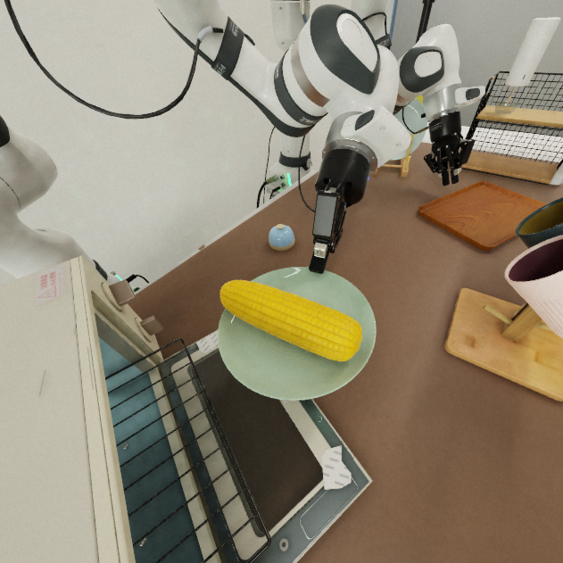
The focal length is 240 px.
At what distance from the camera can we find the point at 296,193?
2.635ft

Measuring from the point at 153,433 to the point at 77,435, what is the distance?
0.18 metres

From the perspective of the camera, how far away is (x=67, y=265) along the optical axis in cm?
29.5

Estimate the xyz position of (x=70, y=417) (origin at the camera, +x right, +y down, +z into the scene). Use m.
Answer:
(-0.138, 0.091, 0.174)

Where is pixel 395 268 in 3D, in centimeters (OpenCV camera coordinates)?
(25.8, -2.7, 51.8)

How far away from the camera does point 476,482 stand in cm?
26.0

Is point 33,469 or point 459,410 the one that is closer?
point 33,469

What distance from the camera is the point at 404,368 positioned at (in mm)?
363

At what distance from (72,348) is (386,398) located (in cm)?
36.5

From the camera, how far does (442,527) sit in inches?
9.44

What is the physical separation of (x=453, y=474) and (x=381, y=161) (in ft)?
1.38

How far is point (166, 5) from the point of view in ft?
0.98

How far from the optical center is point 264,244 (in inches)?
24.63

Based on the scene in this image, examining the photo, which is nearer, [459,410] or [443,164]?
[459,410]

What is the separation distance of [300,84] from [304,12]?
490mm

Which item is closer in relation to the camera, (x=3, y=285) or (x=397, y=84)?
(x=3, y=285)

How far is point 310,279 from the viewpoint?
348 mm

